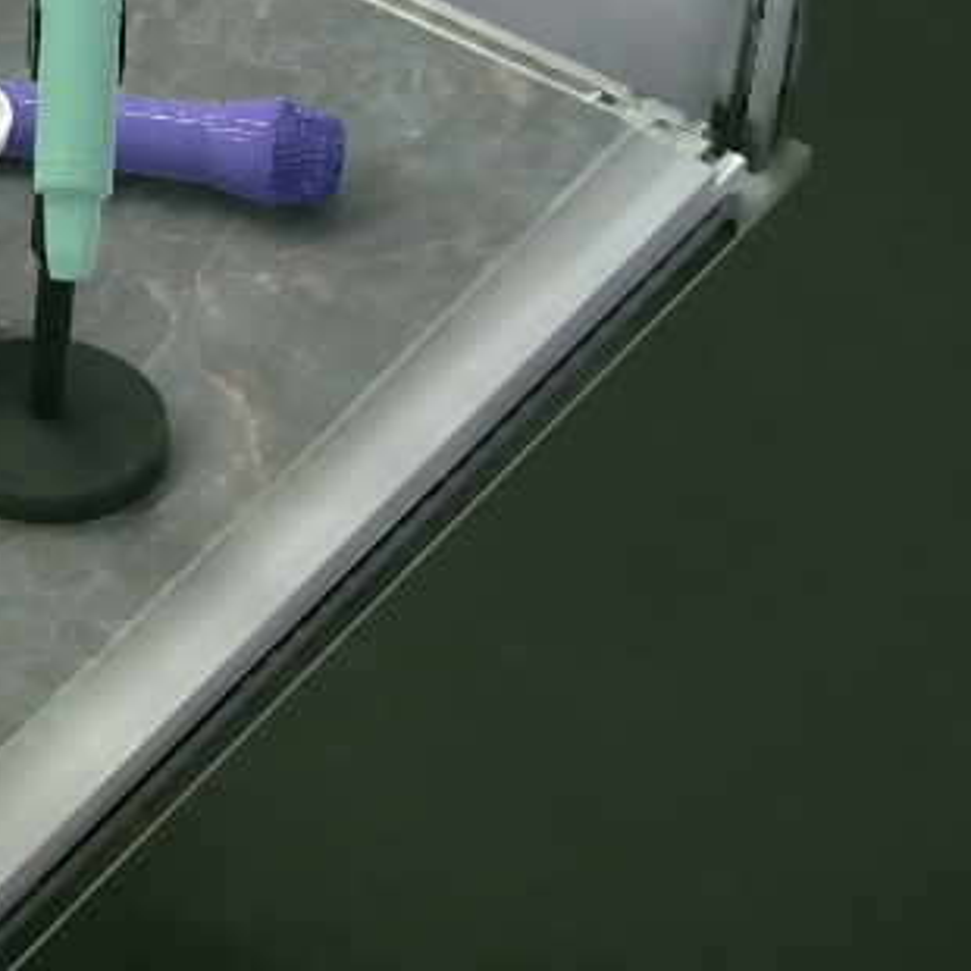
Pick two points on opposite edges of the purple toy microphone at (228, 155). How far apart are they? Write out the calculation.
Physical size ≈ 3.9 cm
Edge pixels: (228, 190), (229, 103)
Size in the image = sqrt((229 - 228)^2 + (190 - 103)^2) = 87 px
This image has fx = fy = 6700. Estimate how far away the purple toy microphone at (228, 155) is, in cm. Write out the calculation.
Distance = focal length * physical size / size in the image = 6700 * 3.9 / 87 = 300.3 cm
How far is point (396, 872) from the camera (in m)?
3.819
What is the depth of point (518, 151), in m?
3.109
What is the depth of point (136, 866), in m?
3.806
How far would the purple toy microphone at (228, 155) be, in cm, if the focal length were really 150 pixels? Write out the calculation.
Distance = focal length * physical size / size in the image = 150 * 3.9 / 87 = 6.7 cm
